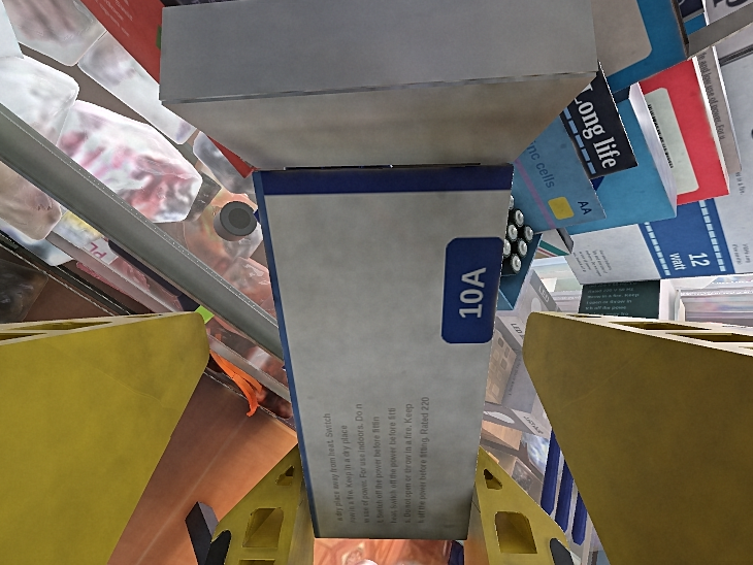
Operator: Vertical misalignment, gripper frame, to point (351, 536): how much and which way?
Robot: Down 9.0 cm
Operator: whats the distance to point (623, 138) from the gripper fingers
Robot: 16.1 cm
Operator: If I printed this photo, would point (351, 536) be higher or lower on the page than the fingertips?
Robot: Lower
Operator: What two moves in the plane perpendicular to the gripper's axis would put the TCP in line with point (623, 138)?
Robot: Right 12.1 cm, up 5.2 cm
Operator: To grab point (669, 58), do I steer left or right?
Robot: Right
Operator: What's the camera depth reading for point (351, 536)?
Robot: 12.3 cm
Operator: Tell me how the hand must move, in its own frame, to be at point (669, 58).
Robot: Right 12.8 cm, up 8.4 cm, forward 8.6 cm
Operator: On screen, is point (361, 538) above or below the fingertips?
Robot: Below
